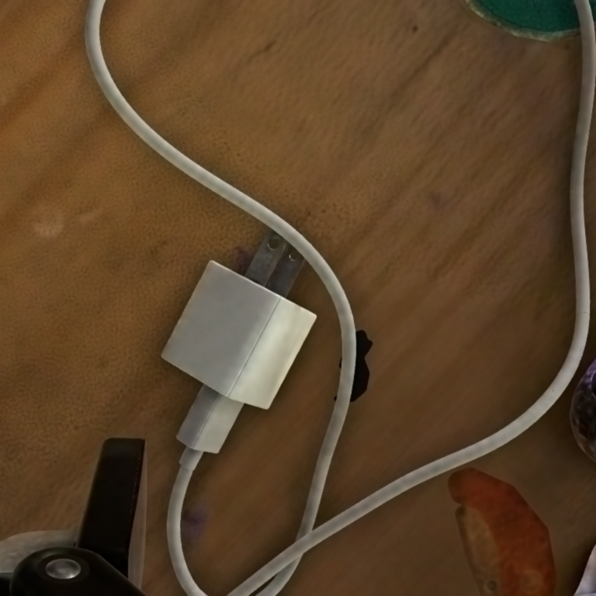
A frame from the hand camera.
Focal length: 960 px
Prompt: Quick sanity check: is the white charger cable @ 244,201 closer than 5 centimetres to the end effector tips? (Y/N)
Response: N

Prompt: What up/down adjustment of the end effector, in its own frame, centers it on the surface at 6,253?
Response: up by 1.5 centimetres

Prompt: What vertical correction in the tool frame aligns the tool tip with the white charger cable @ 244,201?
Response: up by 3.5 centimetres

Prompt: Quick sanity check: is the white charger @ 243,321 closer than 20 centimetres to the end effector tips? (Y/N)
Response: Y

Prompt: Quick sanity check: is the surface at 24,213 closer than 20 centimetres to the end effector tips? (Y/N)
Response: Y

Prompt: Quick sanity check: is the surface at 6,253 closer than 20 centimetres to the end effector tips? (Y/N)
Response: Y

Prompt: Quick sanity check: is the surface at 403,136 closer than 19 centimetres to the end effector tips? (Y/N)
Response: Y

